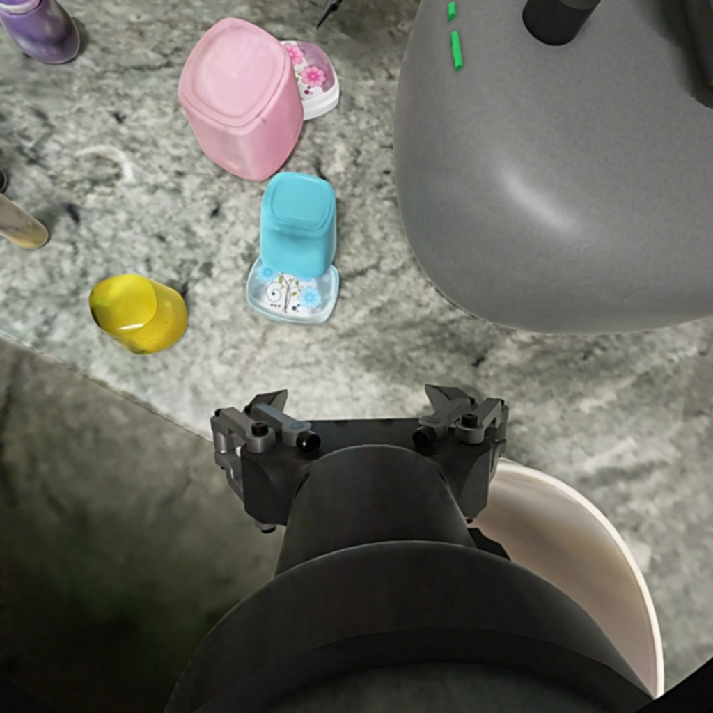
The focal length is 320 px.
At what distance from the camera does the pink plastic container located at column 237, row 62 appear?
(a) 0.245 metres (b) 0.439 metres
b

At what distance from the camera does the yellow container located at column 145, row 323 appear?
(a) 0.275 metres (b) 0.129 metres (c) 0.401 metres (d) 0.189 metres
c

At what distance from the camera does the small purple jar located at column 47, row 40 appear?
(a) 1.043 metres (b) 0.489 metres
b

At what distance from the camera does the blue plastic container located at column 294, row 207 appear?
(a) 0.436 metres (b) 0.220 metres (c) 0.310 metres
a

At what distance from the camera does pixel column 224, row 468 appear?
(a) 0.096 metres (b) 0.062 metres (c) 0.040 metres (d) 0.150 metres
d

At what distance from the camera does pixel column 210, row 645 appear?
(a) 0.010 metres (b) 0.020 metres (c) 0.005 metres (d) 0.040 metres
d

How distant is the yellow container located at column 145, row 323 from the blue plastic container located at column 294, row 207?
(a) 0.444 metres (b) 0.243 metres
b

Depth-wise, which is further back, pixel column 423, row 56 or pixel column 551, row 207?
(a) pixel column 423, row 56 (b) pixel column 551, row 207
a

